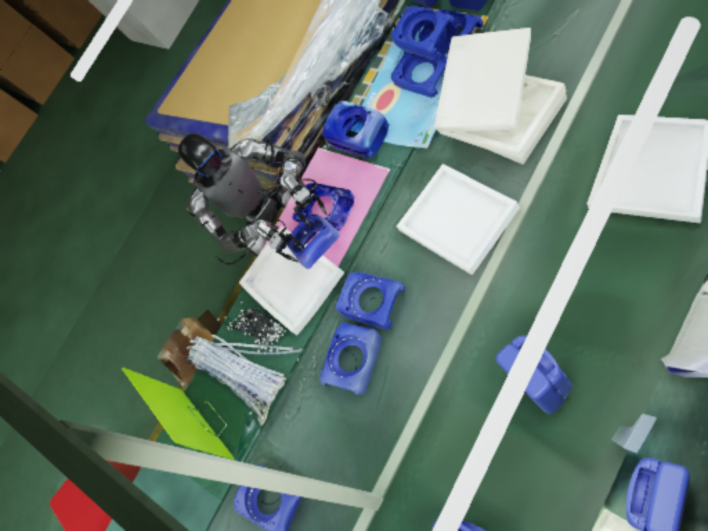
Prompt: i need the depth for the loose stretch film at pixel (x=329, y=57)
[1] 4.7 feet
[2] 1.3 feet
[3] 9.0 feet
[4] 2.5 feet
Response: 3

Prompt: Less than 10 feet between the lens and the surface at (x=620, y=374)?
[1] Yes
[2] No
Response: 1

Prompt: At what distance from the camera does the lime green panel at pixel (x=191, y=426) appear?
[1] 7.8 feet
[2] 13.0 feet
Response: 1

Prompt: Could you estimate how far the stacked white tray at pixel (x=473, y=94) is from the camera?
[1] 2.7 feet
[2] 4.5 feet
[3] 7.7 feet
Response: 3

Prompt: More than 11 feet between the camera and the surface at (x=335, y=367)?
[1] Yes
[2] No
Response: 2

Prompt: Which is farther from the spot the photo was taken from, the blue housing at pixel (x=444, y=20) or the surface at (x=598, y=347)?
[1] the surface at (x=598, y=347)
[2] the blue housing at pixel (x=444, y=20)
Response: 2

